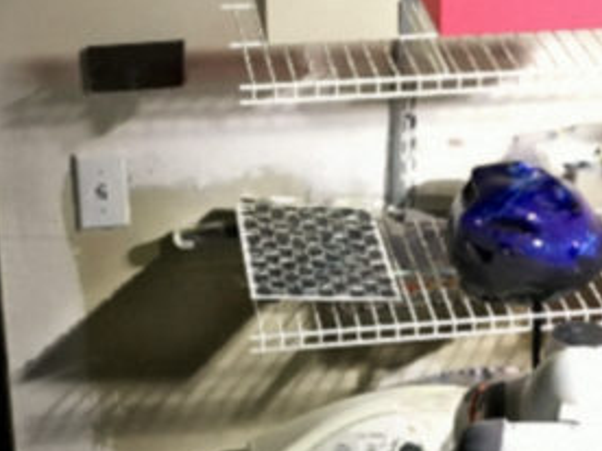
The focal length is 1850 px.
(1) Which lies at the greater depth: the spot at pixel column 585, row 112 or the spot at pixel column 531, row 393?
Solution: spot at pixel column 585, row 112
(2) How far off is the checkered board located at column 271, row 236 from whoever took this picture? Use m. Number only.
Solution: 2.53
(3) In three-dimensional space, how far apart are the spot at pixel column 531, row 393 and the checkered board located at column 271, row 236? Use m. Number only.
Solution: 0.95
(4) Let me know the depth of the blue helmet located at column 526, row 218. Use m. Number only.
Solution: 2.43
(5) i need the depth for the spot at pixel column 439, row 192
Use m. Number only.
Solution: 2.70
(6) From this vantage point, how far off is the spot at pixel column 182, row 57? Use m. Number only.
Solution: 2.55
(7) Checking: how far is the spot at pixel column 382, row 70 from my camera right now? Use m. Number only.
Solution: 2.61
(8) How far away does the spot at pixel column 446, row 404 sit from the point where this was shot? Use m. Number only.
Solution: 2.53
